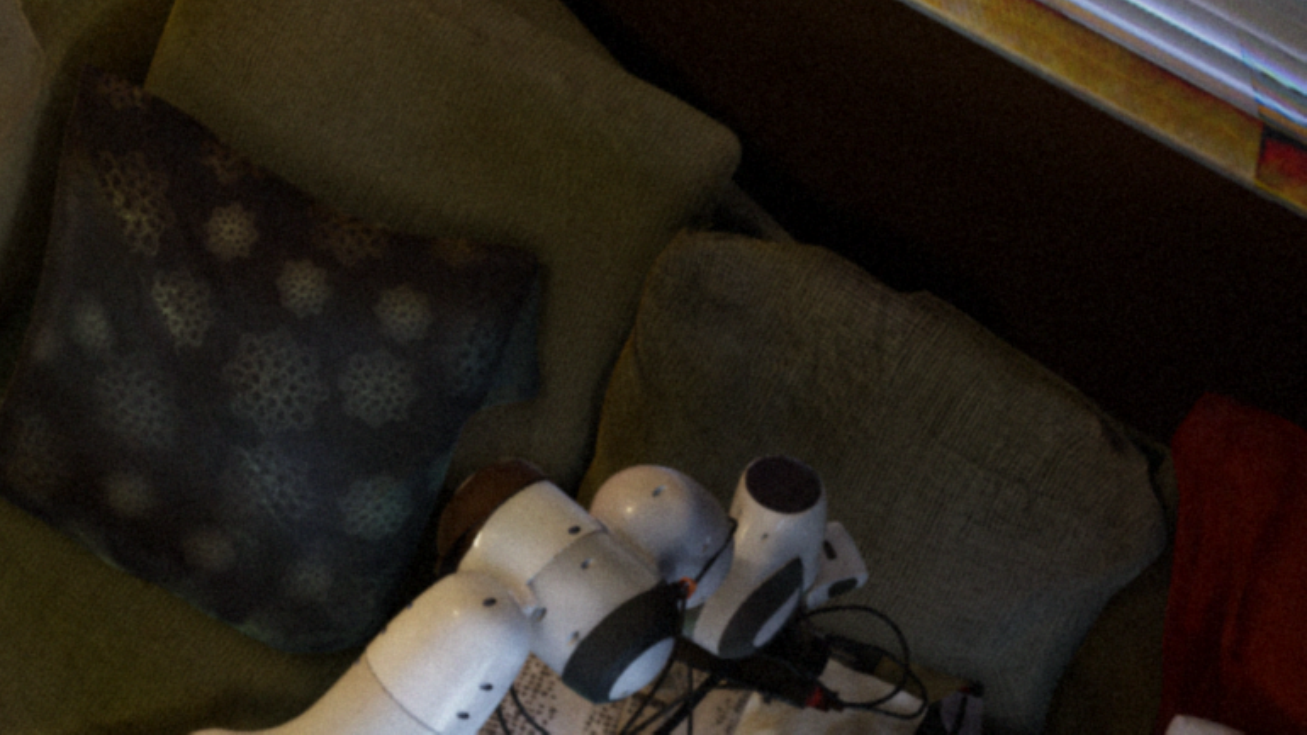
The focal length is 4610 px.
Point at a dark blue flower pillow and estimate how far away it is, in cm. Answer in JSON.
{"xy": [241, 462], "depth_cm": 449.9}
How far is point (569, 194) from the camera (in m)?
4.455
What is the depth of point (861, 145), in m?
4.804
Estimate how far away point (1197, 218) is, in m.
4.566
